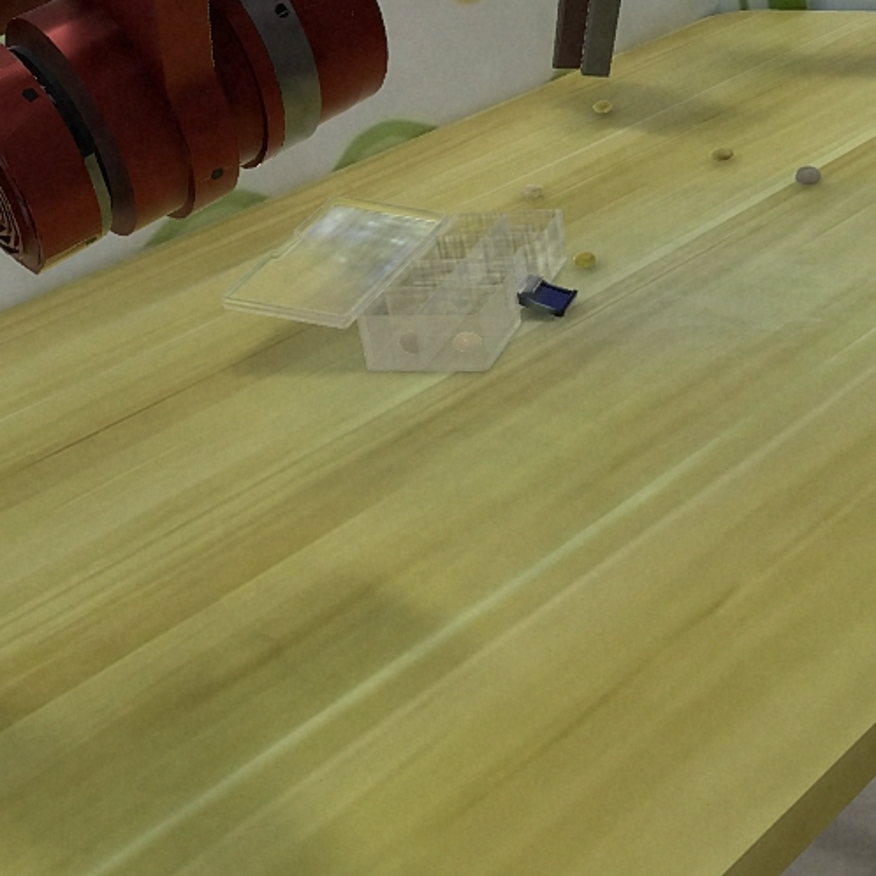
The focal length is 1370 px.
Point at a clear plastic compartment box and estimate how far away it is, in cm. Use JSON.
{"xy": [412, 277], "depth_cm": 70.0}
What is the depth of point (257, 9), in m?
0.380
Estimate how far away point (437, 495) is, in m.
0.535
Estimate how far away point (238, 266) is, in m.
0.823
